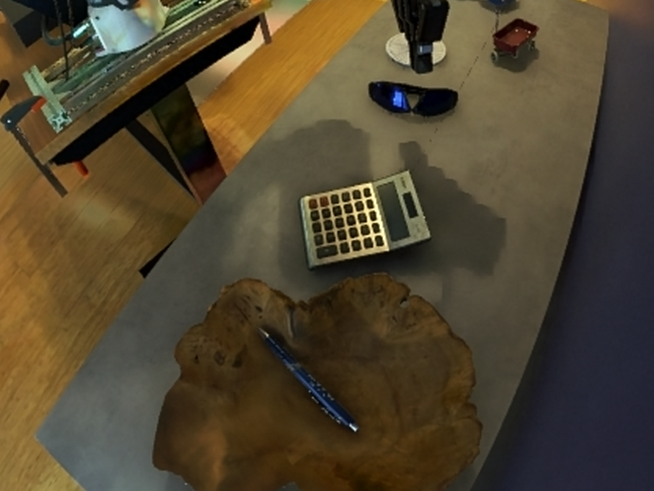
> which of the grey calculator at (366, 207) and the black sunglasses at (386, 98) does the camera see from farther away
The black sunglasses
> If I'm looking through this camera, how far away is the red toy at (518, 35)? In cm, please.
67.8 cm
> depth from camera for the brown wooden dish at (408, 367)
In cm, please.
42.7 cm
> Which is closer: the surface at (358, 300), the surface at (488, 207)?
The surface at (358, 300)
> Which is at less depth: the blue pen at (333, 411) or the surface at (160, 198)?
The blue pen at (333, 411)
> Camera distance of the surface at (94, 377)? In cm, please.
46.9 cm
